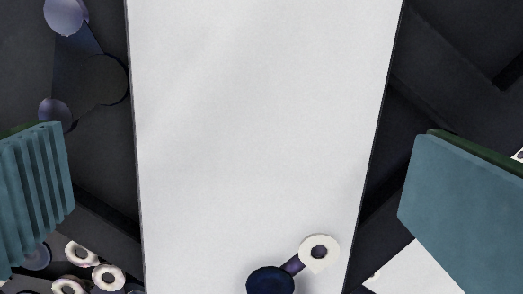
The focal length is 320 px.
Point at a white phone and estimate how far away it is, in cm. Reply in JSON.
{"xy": [229, 241], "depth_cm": 10.9}
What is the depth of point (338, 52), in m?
0.086
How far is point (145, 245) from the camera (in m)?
0.112
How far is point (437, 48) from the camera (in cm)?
9.2
